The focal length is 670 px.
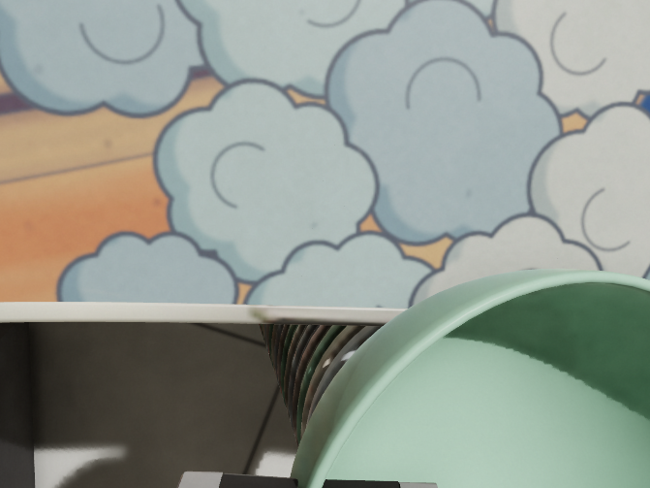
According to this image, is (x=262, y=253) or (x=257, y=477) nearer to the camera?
(x=257, y=477)

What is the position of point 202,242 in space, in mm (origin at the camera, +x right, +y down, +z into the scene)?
(-23, 0, 125)

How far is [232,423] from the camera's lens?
412 millimetres

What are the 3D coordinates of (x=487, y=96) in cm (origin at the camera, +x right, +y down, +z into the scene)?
(3.2, -2.9, 12.9)

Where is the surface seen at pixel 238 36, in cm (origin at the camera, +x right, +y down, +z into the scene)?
(-1.6, -3.7, 11.9)

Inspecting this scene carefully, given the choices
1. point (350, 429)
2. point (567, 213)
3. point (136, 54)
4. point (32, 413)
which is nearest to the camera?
point (350, 429)

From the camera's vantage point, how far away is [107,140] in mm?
119

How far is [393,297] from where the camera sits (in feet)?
0.44

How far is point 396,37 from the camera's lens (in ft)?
0.41

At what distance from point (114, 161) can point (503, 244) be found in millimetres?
77

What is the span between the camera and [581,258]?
0.14m

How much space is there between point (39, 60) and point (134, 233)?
1.34 inches

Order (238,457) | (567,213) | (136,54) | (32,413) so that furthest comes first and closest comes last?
(238,457)
(32,413)
(567,213)
(136,54)

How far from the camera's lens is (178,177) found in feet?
0.40

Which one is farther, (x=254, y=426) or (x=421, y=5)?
(x=254, y=426)

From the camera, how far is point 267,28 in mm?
120

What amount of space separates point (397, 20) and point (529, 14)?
2.6cm

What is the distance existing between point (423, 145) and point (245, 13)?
41 millimetres

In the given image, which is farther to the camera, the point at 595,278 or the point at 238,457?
the point at 238,457

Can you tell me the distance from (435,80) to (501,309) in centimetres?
4.6

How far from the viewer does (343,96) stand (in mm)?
124

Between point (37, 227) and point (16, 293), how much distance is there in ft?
0.04

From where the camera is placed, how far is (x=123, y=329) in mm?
390
